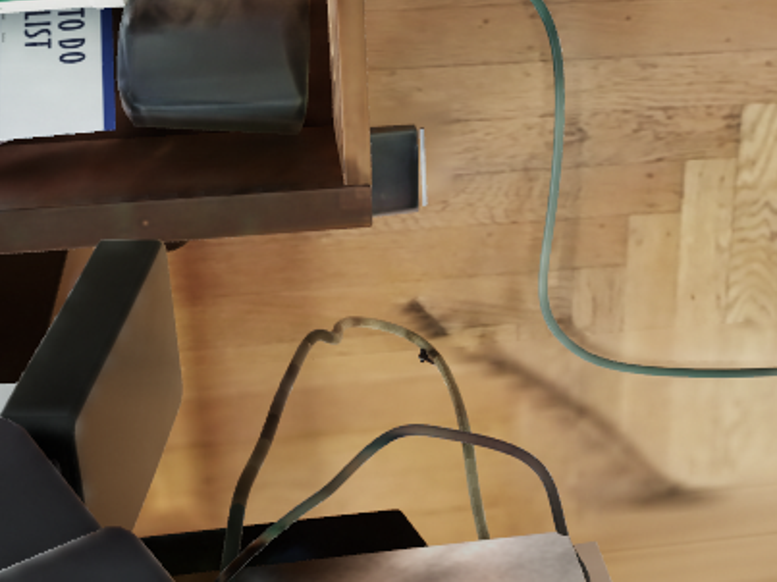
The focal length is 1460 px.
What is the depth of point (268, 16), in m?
0.65
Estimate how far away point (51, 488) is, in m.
0.11
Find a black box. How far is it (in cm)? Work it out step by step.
Position in the image: (226, 51)
Edge pixels: (118, 51), (308, 61)
Apparent size = √((308 − 118)² + (61 − 51)²) = 190 px
Actual size ≈ 8.2 cm
Depth = focal length × actual size / apparent size = 1460 × 8.2 / 190 = 63.0 cm
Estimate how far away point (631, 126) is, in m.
1.33
